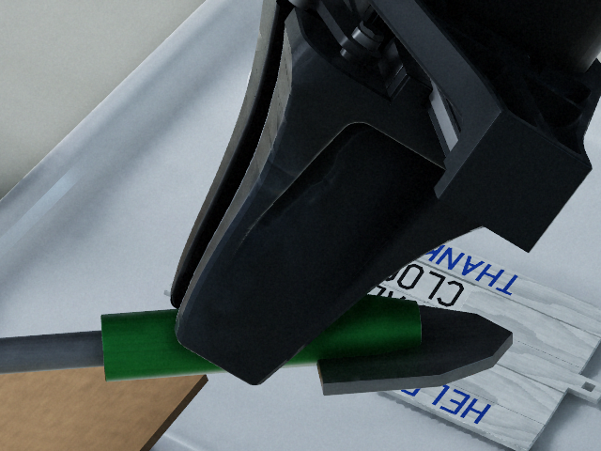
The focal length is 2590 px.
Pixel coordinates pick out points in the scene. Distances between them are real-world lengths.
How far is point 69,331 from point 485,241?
0.127 meters

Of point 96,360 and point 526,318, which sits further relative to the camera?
point 526,318

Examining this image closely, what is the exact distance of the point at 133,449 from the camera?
639mm

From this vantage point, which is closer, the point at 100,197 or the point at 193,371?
the point at 193,371

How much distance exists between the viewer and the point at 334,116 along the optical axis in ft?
1.603

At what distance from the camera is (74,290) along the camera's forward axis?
29.41 inches

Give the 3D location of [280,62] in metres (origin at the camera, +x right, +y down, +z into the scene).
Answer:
(-0.004, -0.032, 0.506)

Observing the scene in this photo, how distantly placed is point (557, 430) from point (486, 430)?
21 millimetres

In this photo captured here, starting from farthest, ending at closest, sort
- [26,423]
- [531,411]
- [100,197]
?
[100,197] → [531,411] → [26,423]

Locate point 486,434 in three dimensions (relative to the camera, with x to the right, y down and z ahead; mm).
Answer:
(51, 57, 709)

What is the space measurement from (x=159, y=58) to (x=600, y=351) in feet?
0.559

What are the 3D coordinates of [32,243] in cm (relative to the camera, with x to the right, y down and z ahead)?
(-7.8, 0.5, 75.7)

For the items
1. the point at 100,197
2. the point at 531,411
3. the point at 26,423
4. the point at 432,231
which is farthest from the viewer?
the point at 100,197

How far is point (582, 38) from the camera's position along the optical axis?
493 millimetres

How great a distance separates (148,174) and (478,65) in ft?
1.066

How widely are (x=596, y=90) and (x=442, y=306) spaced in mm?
253

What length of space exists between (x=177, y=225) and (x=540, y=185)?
0.336 meters

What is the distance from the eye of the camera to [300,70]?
486mm

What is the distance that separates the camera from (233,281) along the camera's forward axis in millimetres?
518

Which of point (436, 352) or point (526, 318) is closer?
point (436, 352)

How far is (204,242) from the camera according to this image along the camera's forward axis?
534 mm

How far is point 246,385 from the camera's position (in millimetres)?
723

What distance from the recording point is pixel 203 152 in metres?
0.790
